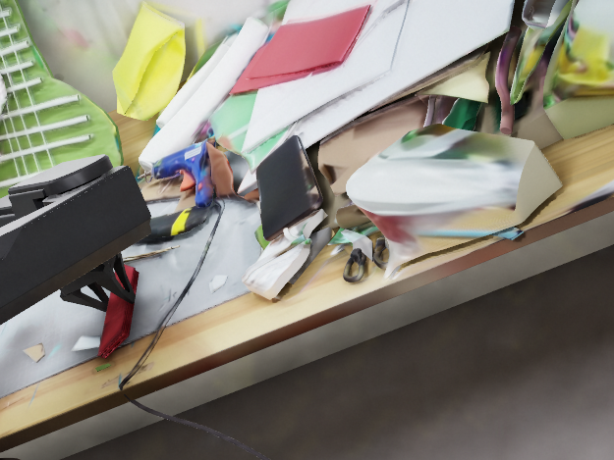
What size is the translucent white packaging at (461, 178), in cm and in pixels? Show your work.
Actual size ≈ 21.9 cm
Opposite edges: (368, 218), (537, 146)
Size in pixels = sqrt((537 - 368)^2 + (218 - 146)^2) = 184 px
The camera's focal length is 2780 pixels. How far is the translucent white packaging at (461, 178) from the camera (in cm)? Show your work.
Depth = focal length * actual size / size in pixels = 2780 * 21.9 / 184 = 330.9 cm
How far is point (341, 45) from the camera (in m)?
3.48
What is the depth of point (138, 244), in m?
3.60
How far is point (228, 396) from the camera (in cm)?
449.9
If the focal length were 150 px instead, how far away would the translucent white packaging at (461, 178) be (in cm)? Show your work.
Depth = focal length * actual size / size in pixels = 150 * 21.9 / 184 = 17.9 cm
